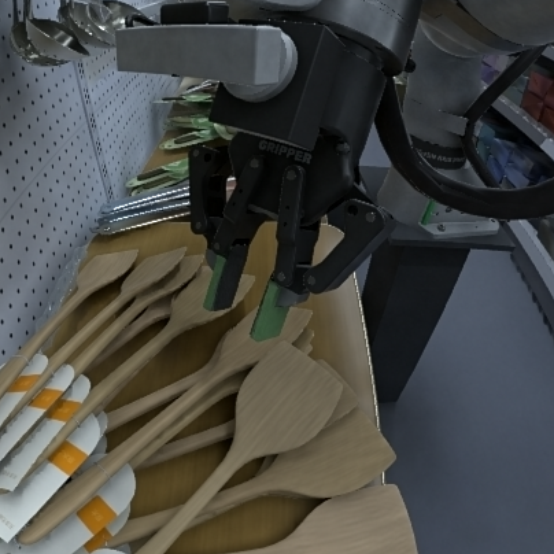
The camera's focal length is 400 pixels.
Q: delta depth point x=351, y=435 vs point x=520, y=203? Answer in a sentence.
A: The depth of point x=351, y=435 minus the depth of point x=520, y=203 comes out to 13.0 centimeters.
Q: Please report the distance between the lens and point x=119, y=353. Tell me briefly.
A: Point x=119, y=353 sits 43.4 centimeters from the camera.
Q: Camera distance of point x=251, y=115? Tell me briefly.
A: Point x=251, y=115 is at a depth of 18.5 centimeters.
